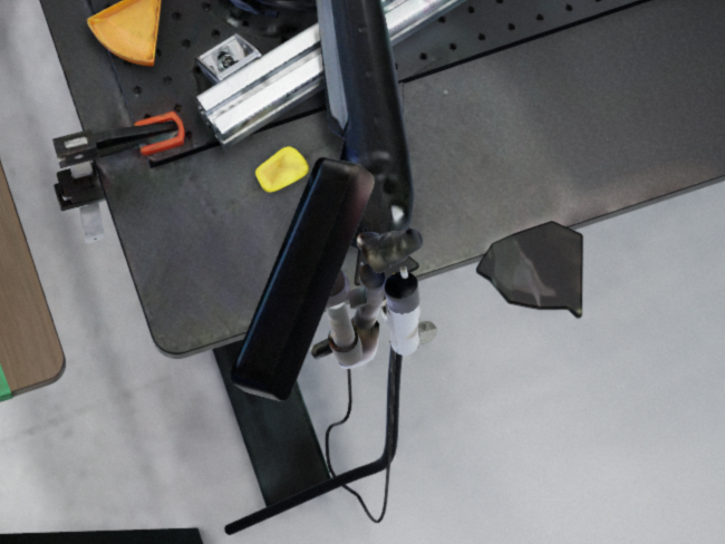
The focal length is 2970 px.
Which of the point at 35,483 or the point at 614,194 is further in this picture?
the point at 35,483

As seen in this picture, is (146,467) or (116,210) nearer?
(116,210)

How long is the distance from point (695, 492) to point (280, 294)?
1.08 meters

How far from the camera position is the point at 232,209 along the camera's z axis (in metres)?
2.40

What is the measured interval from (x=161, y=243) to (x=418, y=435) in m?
0.74

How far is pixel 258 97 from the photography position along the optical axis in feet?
7.78

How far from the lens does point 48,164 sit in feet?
10.35

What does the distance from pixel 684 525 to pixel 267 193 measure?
2.684ft

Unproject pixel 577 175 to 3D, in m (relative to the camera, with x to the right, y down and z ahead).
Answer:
(0.174, -0.078, 2.406)

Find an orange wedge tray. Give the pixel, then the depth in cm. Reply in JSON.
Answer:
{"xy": [135, 12], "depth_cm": 243.0}

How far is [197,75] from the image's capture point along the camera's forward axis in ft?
7.94

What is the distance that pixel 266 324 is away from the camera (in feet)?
6.76

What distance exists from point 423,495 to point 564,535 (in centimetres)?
15.0

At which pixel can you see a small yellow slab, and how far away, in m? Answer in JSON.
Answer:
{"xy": [272, 175], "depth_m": 2.396}

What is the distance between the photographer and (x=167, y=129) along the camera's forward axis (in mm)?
2387

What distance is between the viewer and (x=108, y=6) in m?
2.44

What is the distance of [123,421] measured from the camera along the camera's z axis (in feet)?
10.08

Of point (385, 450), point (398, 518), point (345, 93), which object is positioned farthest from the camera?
point (398, 518)

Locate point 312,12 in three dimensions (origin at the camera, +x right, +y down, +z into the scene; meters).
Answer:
(-0.041, -0.213, 2.432)
